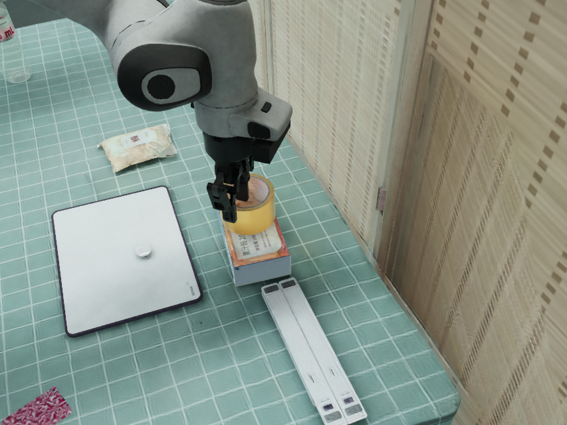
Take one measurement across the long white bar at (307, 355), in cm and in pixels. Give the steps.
Actual size: about 6.2 cm
Edges: (293, 363), (329, 344)
Size in the image = sqrt((329 - 293)^2 + (363 - 344)^2) = 41 px
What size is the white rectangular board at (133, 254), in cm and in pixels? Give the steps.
Actual size: about 22.4 cm
Edges: (58, 276), (184, 240)
Size in the image = sqrt((184 - 58)^2 + (276 - 240)^2) = 131 px
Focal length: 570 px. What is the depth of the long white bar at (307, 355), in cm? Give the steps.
Depth = focal length * actual size / size in the image = 570 * 6.2 / 41 = 86.2 cm
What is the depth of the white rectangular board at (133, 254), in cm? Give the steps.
Depth = focal length * actual size / size in the image = 570 * 22.4 / 131 = 97.5 cm
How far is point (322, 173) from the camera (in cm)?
113.7
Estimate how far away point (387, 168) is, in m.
0.860
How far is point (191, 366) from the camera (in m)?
0.867
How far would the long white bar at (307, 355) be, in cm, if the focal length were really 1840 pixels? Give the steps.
Depth = focal length * actual size / size in the image = 1840 * 6.2 / 41 = 278.2 cm
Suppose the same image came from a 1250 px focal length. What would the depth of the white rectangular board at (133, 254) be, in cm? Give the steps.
Depth = focal length * actual size / size in the image = 1250 * 22.4 / 131 = 213.7 cm
